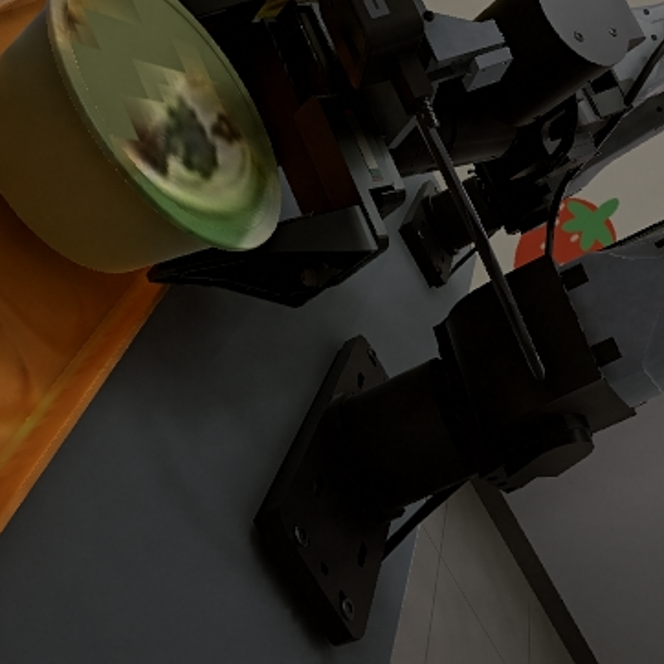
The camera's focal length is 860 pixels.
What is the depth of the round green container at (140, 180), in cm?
26.8
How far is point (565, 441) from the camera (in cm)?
37.4
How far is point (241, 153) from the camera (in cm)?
32.9
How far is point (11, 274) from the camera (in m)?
0.288
